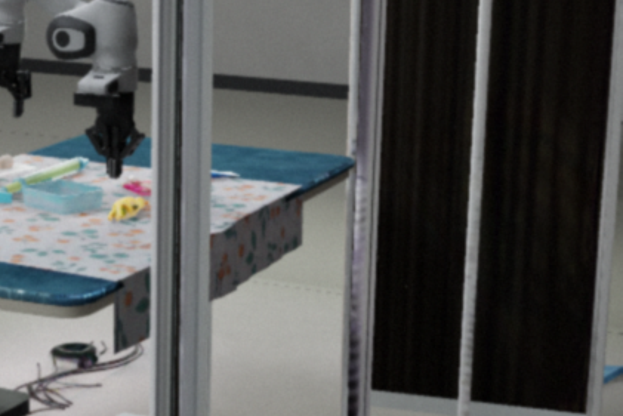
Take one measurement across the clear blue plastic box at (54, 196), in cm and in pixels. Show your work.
Physical span: about 15.7 cm
Edge pixels: (24, 196), (101, 196)
Span in pixels = 101 - 24 = 77 px
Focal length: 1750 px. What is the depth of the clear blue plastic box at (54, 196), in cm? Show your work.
Depth = focal length * physical span / span in pixels = 1750 * 15.7 / 77 = 356.8 cm
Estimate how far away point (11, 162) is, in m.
3.860
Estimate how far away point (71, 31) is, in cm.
333.3
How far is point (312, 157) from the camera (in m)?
4.081
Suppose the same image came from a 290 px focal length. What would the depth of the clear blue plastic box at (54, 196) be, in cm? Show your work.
Depth = focal length * physical span / span in pixels = 290 * 15.7 / 77 = 59.1 cm
